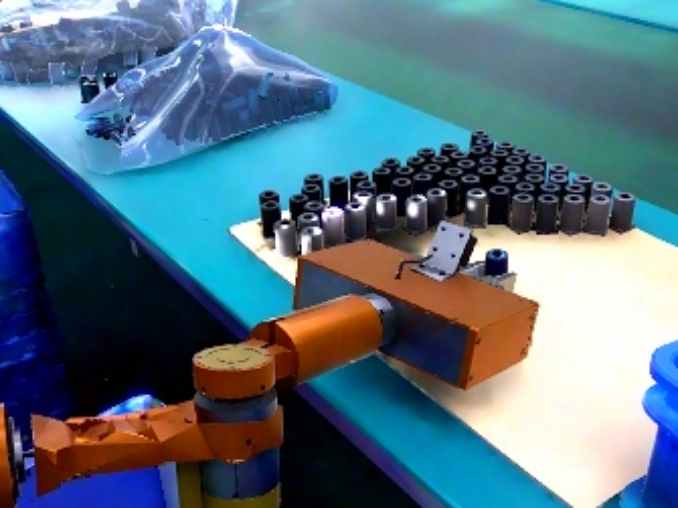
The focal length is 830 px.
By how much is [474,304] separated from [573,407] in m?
0.105

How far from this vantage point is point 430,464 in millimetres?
538

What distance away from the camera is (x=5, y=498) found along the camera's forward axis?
40.7 cm

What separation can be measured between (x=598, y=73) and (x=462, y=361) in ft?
2.658

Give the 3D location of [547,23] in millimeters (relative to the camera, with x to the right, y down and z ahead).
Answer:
(352, -387, 1441)

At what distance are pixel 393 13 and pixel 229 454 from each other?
4.051ft

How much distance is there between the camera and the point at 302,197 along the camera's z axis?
0.806m

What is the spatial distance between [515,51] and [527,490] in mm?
937

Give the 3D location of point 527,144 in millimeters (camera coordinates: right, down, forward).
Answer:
(224, -129, 1004)

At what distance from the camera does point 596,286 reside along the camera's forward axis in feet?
2.327

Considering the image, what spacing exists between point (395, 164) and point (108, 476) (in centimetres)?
49.4

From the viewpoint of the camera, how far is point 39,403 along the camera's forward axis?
1.598 m

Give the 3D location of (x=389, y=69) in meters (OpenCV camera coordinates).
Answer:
(0.075, -0.275, 1.269)

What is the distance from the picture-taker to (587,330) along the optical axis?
65.4 cm

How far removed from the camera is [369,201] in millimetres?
797

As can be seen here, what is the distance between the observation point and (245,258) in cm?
78.4

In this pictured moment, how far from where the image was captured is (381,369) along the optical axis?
0.628m

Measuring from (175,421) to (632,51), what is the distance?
1.063 m
